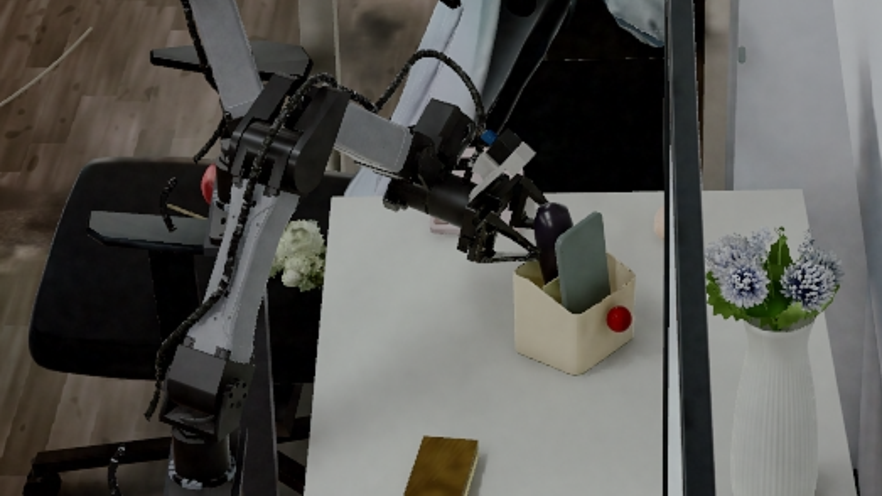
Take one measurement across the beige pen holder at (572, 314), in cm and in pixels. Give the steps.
Actual size ~ 14.1 cm
Edge pixels: (514, 316), (633, 312)
Apparent size = sqrt((633 - 514)**2 + (316 - 312)**2) = 119 px
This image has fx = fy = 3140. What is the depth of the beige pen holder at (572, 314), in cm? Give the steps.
Distance from the camera = focal length * actual size / apparent size = 3140 * 14.1 / 119 = 372.1 cm
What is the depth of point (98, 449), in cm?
475.5
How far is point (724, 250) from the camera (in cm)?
328.0
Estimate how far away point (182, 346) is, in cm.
344.3
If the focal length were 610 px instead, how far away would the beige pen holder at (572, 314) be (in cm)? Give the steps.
Distance from the camera = focal length * actual size / apparent size = 610 * 14.1 / 119 = 72.3 cm
